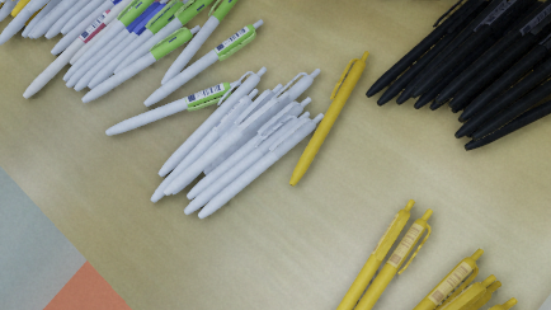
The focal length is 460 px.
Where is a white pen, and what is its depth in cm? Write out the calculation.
Location: (62, 62)
Edge pixels: (24, 97), (102, 20)
Apparent size = √((102 − 24)² + (97 − 20)²) = 110 px
True size ≈ 12.0 cm
Distance = focal length × true size / apparent size = 460 × 12.0 / 110 = 50.2 cm
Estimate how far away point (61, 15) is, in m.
0.518
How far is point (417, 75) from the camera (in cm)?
40.4
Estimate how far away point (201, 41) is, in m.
0.467
